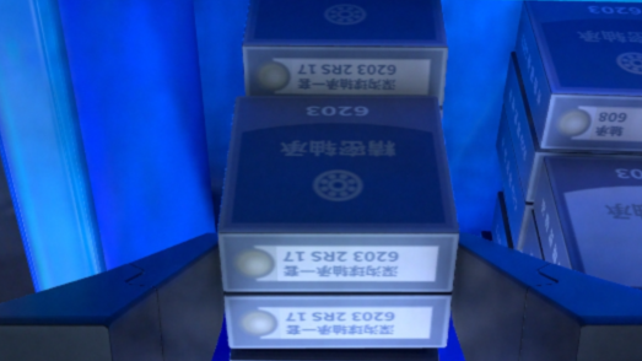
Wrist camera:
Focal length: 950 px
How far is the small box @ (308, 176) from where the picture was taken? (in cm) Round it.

19 cm.

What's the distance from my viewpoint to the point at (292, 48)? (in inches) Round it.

8 in.

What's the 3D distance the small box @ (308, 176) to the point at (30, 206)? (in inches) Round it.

2 in.

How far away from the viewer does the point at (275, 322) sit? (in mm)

190 mm.

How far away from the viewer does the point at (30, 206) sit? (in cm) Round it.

18 cm.

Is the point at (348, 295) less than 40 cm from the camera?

Yes.

